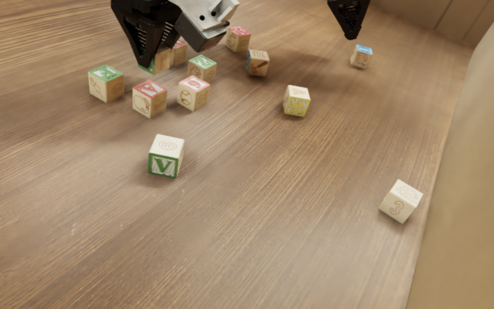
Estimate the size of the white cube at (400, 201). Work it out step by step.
Physical size: about 4.0 cm
Endpoints: (391, 216), (411, 186)
Apparent size = sqrt((411 - 391)^2 + (216 - 186)^2) = 36 px
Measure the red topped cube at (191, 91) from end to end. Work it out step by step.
Physical size: about 4.4 cm
Endpoints: (178, 85), (207, 100)
Apparent size = sqrt((207 - 178)^2 + (100 - 85)^2) = 33 px
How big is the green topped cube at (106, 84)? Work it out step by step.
Physical size: about 4.8 cm
Endpoints: (104, 65), (108, 102)
Apparent size = sqrt((108 - 104)^2 + (102 - 65)^2) = 37 px
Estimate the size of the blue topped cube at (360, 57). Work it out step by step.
Physical size: about 4.1 cm
Endpoints: (357, 66), (365, 47)
Apparent size = sqrt((365 - 357)^2 + (66 - 47)^2) = 21 px
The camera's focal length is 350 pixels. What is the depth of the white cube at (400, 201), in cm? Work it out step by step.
Distance from the camera = focal length * physical size / apparent size = 350 * 4.0 / 36 = 38.9 cm
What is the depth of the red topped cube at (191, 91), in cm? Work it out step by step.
Distance from the camera = focal length * physical size / apparent size = 350 * 4.4 / 33 = 46.7 cm
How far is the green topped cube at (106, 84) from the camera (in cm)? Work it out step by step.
Distance from the camera = focal length * physical size / apparent size = 350 * 4.8 / 37 = 45.4 cm
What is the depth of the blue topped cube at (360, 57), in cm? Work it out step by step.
Distance from the camera = focal length * physical size / apparent size = 350 * 4.1 / 21 = 68.3 cm
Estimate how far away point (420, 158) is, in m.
0.490
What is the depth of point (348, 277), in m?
0.322
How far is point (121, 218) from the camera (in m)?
0.317
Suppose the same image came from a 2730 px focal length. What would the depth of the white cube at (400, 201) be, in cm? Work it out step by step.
Distance from the camera = focal length * physical size / apparent size = 2730 * 4.0 / 36 = 303.3 cm
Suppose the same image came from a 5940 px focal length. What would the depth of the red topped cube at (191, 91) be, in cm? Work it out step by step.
Distance from the camera = focal length * physical size / apparent size = 5940 * 4.4 / 33 = 792.0 cm
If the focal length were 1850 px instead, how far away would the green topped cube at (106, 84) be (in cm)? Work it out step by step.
Distance from the camera = focal length * physical size / apparent size = 1850 * 4.8 / 37 = 240.0 cm
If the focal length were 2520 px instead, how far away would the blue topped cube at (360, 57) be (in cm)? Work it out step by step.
Distance from the camera = focal length * physical size / apparent size = 2520 * 4.1 / 21 = 492.0 cm
